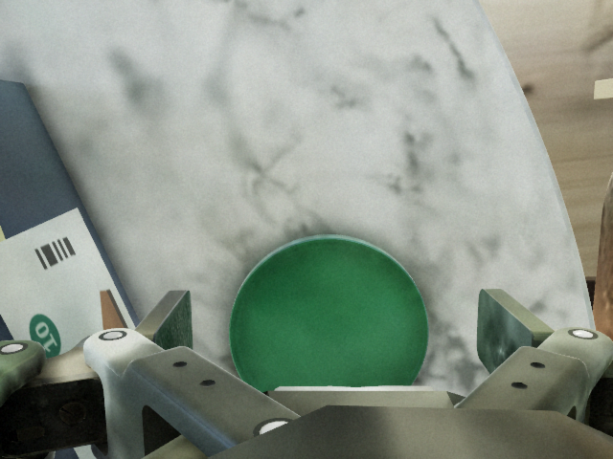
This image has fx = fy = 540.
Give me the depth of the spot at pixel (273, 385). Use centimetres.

23.9 cm

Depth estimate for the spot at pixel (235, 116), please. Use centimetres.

22.4 cm

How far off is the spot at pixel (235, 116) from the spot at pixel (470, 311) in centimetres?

13.3 cm

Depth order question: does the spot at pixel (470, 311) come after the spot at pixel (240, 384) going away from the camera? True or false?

True

